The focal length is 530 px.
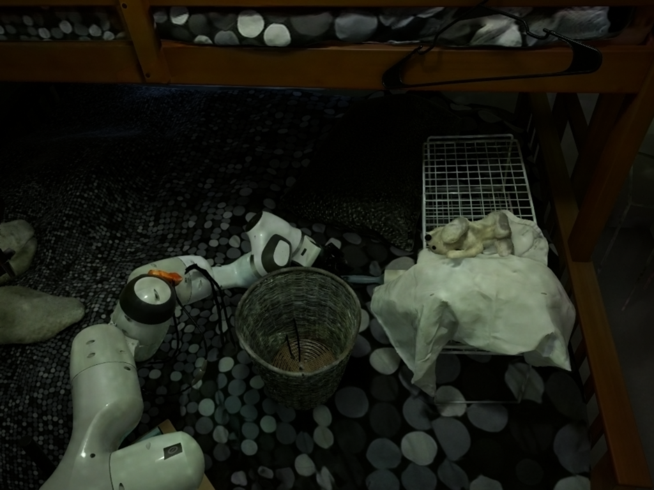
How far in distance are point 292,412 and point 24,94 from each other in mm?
1746

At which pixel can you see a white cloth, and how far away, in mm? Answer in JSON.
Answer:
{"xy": [474, 310], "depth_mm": 1068}

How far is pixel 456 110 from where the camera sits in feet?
7.059

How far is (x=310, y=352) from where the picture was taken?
140.7 cm

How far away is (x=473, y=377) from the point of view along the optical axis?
1339 mm

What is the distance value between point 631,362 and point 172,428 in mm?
1871

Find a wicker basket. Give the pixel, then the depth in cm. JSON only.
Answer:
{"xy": [308, 385], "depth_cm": 114.5}

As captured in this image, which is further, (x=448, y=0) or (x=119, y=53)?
(x=119, y=53)

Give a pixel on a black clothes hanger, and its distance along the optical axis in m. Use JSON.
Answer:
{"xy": [589, 57], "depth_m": 0.849}

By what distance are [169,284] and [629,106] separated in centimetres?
100.3

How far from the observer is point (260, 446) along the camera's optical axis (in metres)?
1.313

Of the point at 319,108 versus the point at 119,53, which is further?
the point at 319,108

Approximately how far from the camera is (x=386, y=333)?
1254 mm

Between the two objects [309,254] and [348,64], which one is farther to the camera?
[309,254]

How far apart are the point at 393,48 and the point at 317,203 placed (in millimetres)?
716

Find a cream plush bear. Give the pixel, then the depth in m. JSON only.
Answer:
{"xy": [472, 240], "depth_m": 1.132}

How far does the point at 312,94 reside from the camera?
233.3cm

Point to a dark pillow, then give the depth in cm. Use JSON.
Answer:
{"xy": [382, 186], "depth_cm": 168.1}

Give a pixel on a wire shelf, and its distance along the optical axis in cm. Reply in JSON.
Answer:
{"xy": [522, 165], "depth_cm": 134.3}

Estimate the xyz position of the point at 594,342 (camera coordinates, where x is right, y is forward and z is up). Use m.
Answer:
(0.620, 1.232, -0.227)

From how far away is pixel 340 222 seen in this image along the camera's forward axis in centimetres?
169.1

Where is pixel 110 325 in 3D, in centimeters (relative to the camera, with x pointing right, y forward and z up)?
(-39.9, 98.3, -14.9)

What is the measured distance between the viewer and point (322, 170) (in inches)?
69.29
